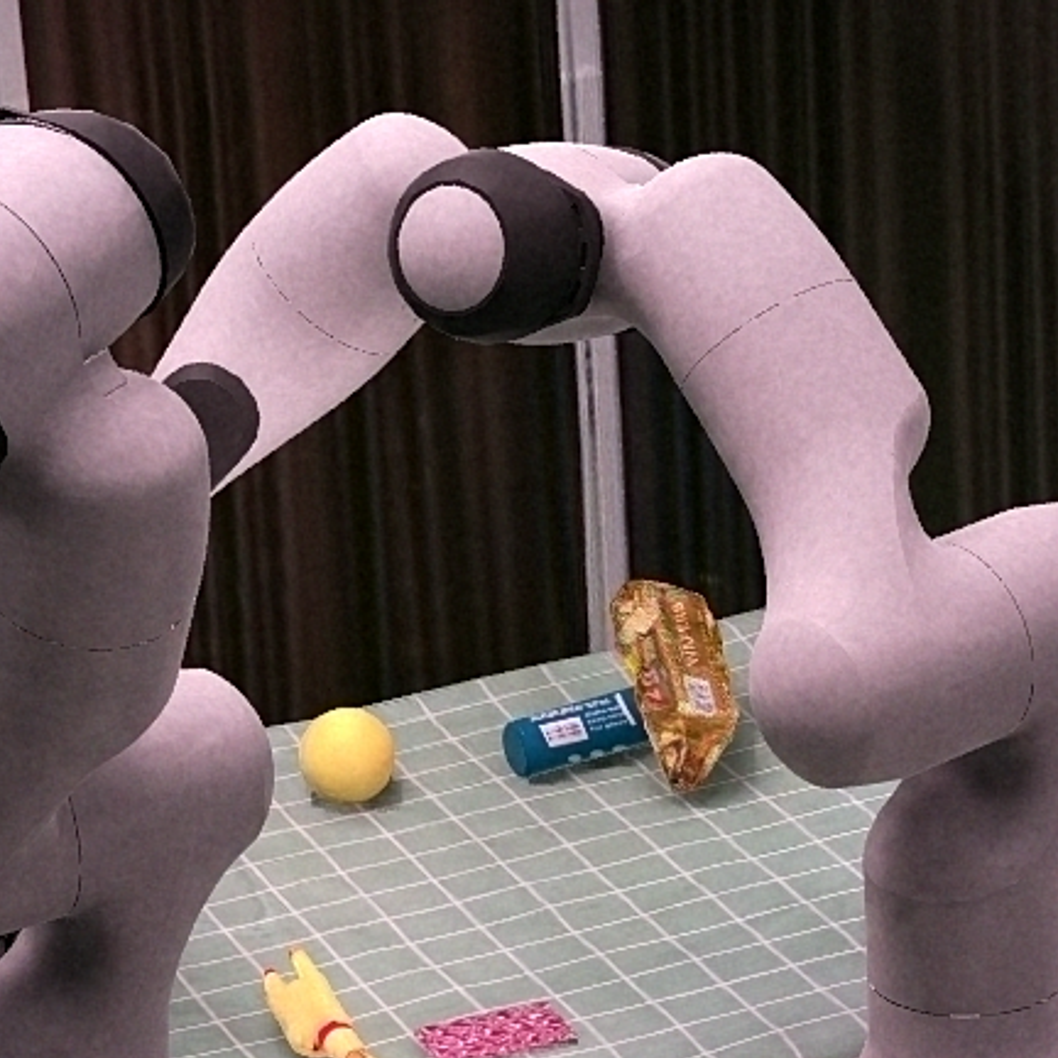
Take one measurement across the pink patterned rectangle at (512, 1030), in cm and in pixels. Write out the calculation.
True size: about 8.6 cm
Edge pixels: (426, 1049), (562, 1019)
Size in the image = sqrt((562 - 426)^2 + (1049 - 1019)^2) = 139 px
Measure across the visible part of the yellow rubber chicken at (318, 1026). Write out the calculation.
True size: about 3.6 cm
Edge pixels: (291, 1044), (342, 1011)
Size in the image = sqrt((342 - 291)^2 + (1044 - 1011)^2) = 61 px
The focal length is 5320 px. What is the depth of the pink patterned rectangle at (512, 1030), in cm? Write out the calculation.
Depth = focal length * true size / size in the image = 5320 * 8.6 / 139 = 329.2 cm
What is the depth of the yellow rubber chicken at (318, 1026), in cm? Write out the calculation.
Depth = focal length * true size / size in the image = 5320 * 3.6 / 61 = 314.0 cm
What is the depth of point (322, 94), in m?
3.66
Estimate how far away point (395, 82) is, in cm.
369.5
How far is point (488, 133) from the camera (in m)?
3.76
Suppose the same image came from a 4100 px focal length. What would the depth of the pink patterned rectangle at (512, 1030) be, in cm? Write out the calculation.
Depth = focal length * true size / size in the image = 4100 * 8.6 / 139 = 253.7 cm
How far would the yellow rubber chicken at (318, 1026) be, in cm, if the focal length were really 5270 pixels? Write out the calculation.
Depth = focal length * true size / size in the image = 5270 * 3.6 / 61 = 311.0 cm
